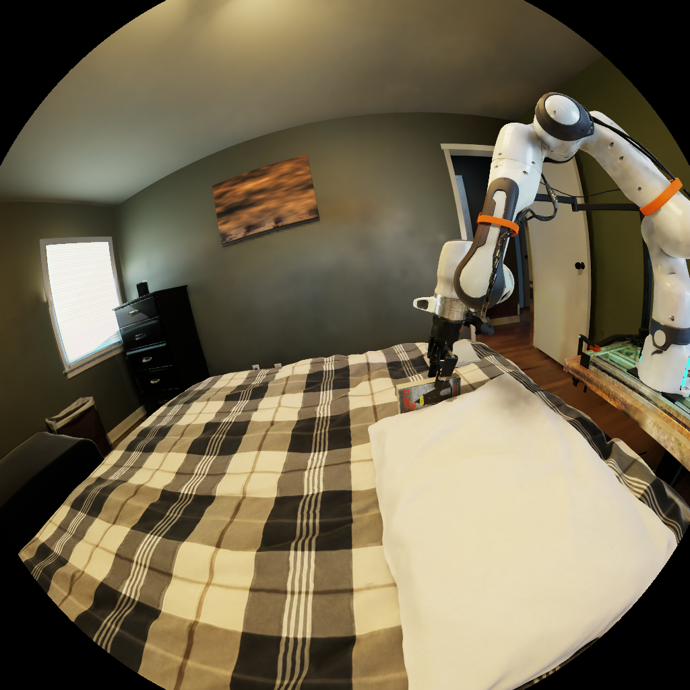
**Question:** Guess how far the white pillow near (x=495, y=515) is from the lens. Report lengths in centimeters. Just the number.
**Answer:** 26.5

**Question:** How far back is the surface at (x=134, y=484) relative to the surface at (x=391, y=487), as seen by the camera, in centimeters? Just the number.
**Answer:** 8.1

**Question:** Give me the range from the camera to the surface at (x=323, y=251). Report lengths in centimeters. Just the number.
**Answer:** 213.4

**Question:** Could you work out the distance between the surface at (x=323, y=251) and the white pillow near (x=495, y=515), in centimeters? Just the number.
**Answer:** 215.6

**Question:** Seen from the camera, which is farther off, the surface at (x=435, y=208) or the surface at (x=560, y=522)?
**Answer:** surface at (x=435, y=208)

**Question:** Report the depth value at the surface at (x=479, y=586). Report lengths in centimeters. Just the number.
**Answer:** 18.0

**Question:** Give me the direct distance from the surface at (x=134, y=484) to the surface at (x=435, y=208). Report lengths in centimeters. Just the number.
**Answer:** 253.5

